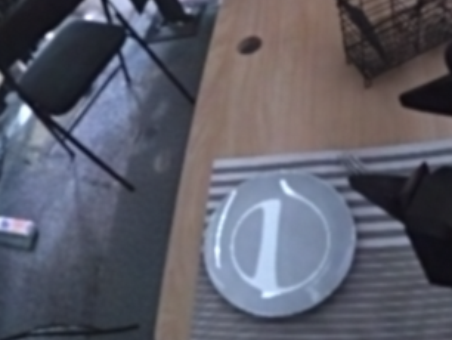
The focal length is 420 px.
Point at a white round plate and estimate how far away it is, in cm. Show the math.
Pixel: (253, 249)
Endpoints: (224, 298), (333, 189)
Size in pixels = √((333 - 224)² + (298 - 189)²) = 154 px
Actual size ≈ 20.2 cm
Distance from the camera = focal length × actual size / size in pixels = 420 × 20.2 / 154 = 55.1 cm
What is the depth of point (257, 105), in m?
0.684
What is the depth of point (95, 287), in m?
1.263
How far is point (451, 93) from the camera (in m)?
0.289
